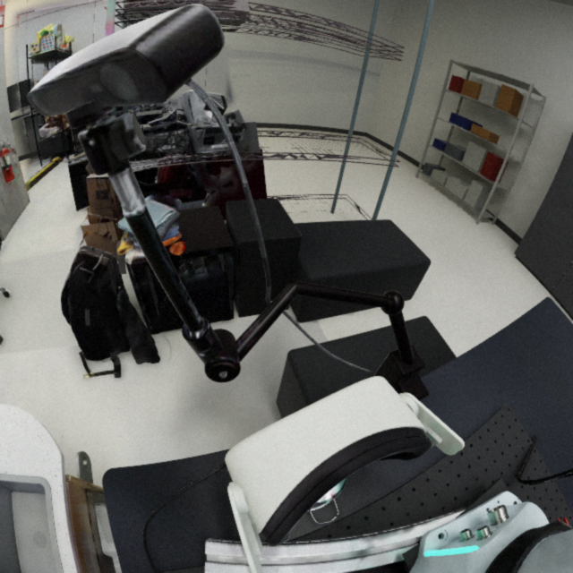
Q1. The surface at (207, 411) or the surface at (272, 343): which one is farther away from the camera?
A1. The surface at (272, 343).

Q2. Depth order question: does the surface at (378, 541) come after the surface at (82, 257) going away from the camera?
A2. Nope

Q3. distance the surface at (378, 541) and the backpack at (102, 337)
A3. Estimated: 46.2 in.

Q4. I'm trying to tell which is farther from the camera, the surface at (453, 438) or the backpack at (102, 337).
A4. The backpack at (102, 337) is farther.

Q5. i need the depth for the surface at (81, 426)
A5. Around 32.9 in.

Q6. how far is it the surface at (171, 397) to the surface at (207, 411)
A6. They're about 6.3 in apart.

